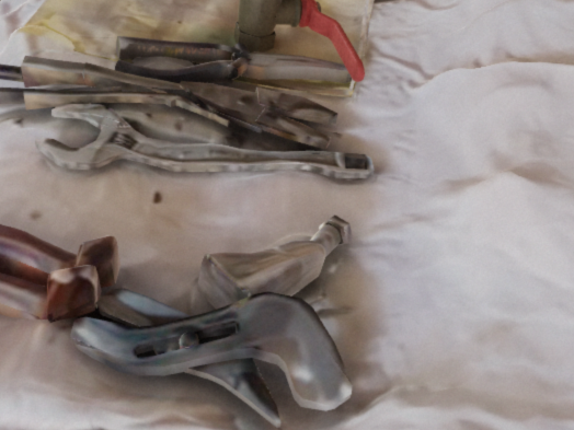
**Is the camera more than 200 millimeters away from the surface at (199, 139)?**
Yes.

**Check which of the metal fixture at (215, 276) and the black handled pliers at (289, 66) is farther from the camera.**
black handled pliers

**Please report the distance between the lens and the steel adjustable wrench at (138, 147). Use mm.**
451

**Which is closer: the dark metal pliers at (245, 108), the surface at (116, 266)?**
surface at (116, 266)

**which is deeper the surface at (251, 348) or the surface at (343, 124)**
surface at (343, 124)

